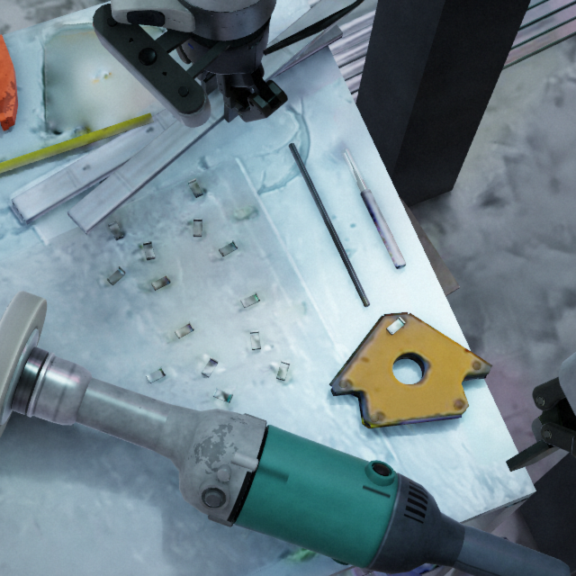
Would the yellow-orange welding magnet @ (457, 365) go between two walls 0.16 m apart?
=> Yep.
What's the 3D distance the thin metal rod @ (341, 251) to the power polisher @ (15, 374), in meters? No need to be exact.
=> 0.3
